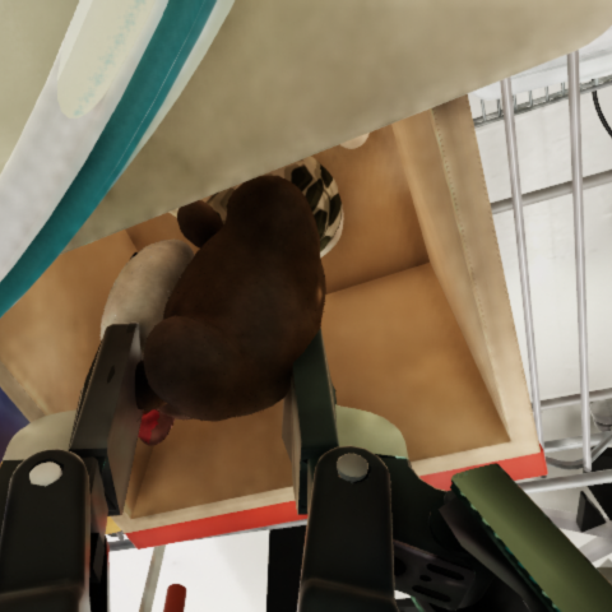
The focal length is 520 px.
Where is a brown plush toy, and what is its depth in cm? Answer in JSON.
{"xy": [232, 301], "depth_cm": 10.5}
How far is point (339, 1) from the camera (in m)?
0.065
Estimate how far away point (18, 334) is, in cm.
12.7
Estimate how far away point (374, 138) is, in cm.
17.0
